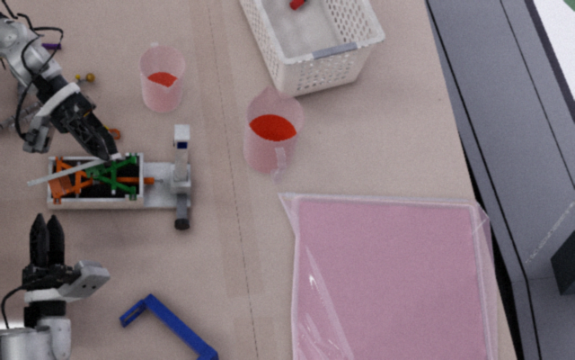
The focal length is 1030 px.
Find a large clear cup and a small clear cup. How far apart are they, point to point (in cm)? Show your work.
Large clear cup: at (281, 135), depth ≈ 165.9 cm
Small clear cup: at (165, 69), depth ≈ 171.4 cm
Difference in the image plane ≈ 22.4 cm
Depth difference = 171.4 - 165.9 = 5.5 cm
Straight-line distance = √(difference in the image plane² + depth difference²) = √(22.4² + 5.5²) = 23.1 cm
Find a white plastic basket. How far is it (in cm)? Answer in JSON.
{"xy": [294, 49], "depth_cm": 179.8}
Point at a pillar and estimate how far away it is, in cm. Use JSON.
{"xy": [181, 143], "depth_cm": 152.1}
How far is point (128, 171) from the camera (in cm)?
164.5
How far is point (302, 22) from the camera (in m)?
1.827
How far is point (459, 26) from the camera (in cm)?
227.8
